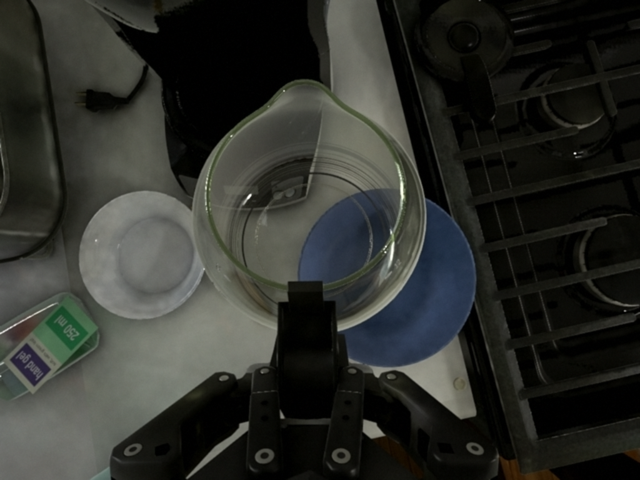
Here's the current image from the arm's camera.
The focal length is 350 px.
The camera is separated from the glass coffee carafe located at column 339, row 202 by 310 mm.
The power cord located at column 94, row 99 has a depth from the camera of 408 mm.
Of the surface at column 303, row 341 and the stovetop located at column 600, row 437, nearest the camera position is the surface at column 303, row 341.
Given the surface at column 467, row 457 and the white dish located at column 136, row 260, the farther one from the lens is the white dish located at column 136, row 260.
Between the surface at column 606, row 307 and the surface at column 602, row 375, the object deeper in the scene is the surface at column 606, row 307.
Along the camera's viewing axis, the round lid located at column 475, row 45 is 382 mm out.
